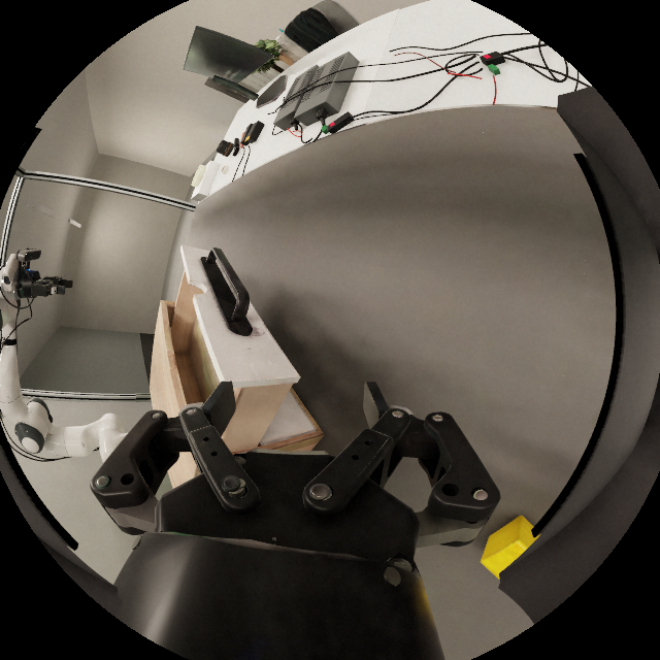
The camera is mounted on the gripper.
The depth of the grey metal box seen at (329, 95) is 37.3 centimeters.
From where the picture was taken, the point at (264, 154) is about 62.7 centimeters away.
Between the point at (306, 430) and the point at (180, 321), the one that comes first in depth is the point at (306, 430).
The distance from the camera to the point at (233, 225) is 67.9 centimeters.
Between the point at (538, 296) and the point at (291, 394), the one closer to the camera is the point at (538, 296).
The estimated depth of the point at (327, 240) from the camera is 39.1 centimeters.
